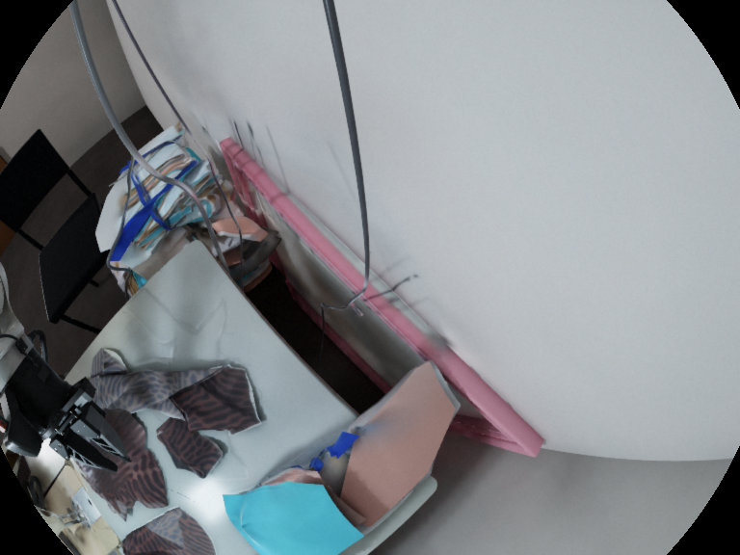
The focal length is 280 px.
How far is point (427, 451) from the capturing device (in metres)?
0.290

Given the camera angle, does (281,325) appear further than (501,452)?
Yes

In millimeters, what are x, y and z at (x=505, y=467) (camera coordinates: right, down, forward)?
(253, 356, 396)

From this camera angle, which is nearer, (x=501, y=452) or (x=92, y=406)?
(x=92, y=406)

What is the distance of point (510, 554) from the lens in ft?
0.684

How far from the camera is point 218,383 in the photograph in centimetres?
32.3

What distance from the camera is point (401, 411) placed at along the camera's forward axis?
30.6cm

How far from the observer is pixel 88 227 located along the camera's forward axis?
26.40 inches

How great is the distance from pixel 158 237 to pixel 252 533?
579 millimetres

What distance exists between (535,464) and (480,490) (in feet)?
0.413

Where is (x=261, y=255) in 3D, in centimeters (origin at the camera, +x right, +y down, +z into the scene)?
(-28.6, -5.7, 69.9)

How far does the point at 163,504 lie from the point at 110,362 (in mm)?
237

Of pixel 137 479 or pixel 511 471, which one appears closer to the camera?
pixel 137 479

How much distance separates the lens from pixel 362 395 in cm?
103.1

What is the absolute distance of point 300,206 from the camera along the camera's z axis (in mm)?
412

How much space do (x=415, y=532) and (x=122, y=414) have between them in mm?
588

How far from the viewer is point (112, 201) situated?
1.419ft
